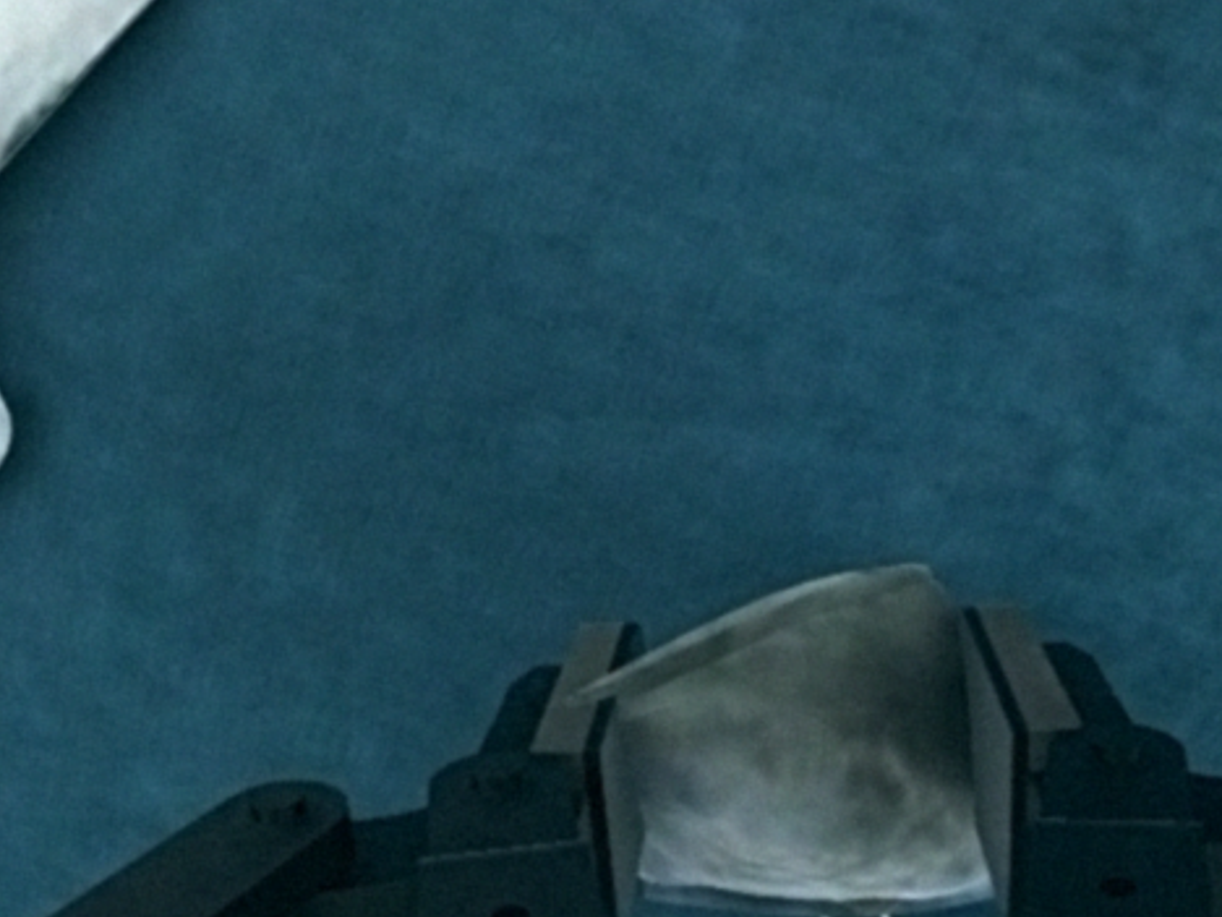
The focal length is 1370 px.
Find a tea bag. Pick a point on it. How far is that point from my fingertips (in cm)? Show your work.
Where the fingertips would meet: at (803, 713), depth ~ 15.2 cm
Tea bag: at (784, 751), depth ~ 13.4 cm
Ahead = object depth - fingertip depth = 13.4 - 15.2 = -1.8 cm
Right of the fingertips ~ -0.2 cm
Down from the fingertips ~ 0.0 cm
Distance = sqrt(ahead**2 + right**2 + down**2) = sqrt((-1.8)**2 + (-0.2)**2 + 0.0**2) = 1.8 cm
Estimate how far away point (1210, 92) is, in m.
0.239
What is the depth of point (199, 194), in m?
0.239
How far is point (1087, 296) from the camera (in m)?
0.246
